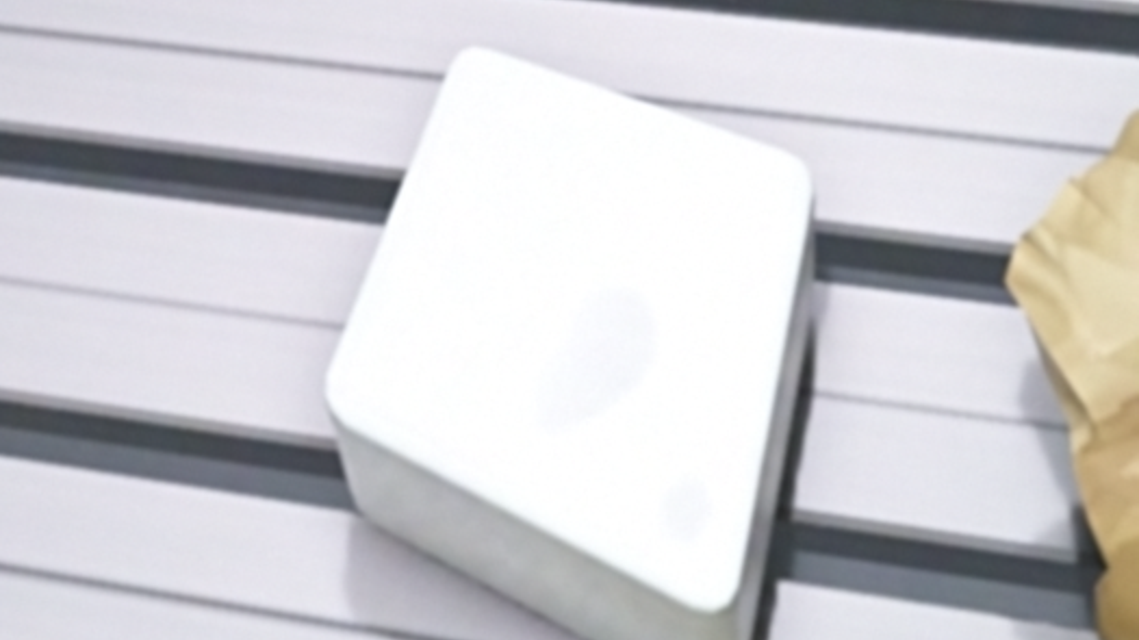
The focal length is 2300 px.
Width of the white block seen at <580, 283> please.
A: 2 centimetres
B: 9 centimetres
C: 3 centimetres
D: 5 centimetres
D
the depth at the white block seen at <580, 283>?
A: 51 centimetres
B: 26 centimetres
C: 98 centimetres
B
